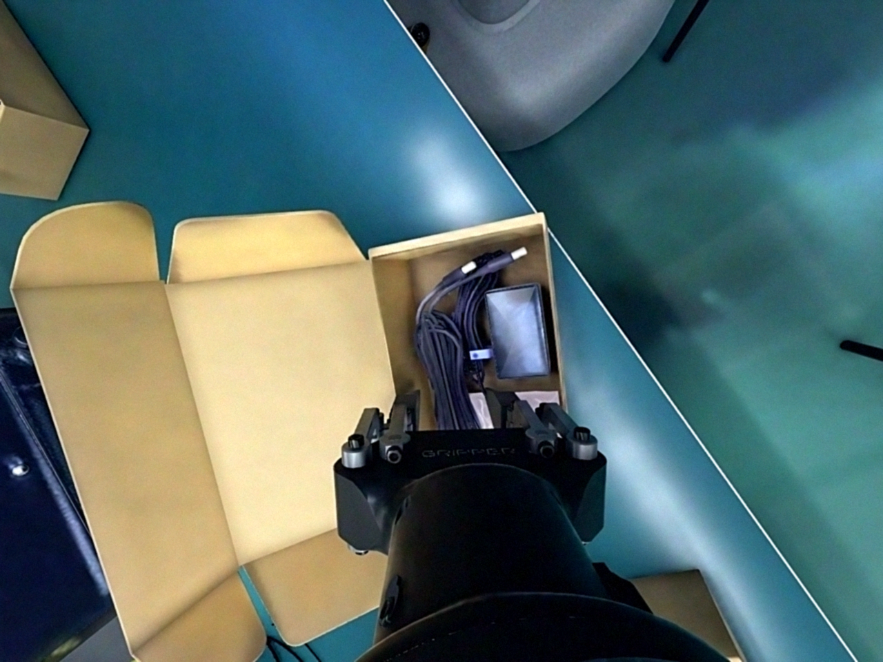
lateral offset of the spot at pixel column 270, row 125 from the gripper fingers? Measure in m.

left by 0.141

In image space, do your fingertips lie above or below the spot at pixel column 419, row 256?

Below

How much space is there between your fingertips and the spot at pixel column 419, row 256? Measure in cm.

9.7

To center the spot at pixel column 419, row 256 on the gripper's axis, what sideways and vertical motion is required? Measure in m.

left by 0.022, up by 0.092

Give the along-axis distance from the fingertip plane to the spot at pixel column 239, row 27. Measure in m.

0.067

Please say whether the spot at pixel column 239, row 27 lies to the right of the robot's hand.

Nope

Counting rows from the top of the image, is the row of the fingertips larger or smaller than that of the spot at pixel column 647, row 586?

Smaller

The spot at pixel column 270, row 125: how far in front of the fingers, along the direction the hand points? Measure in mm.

64

